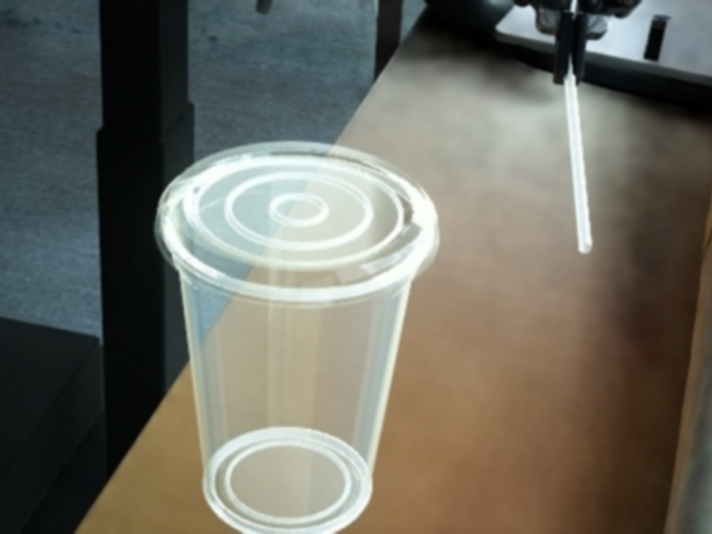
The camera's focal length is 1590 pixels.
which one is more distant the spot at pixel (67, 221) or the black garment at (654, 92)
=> the spot at pixel (67, 221)
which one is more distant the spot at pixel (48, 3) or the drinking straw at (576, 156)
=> the spot at pixel (48, 3)
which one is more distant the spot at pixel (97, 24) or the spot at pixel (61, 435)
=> the spot at pixel (97, 24)
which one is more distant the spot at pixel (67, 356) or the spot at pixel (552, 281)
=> the spot at pixel (67, 356)
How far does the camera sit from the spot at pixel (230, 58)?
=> roughly 256 cm
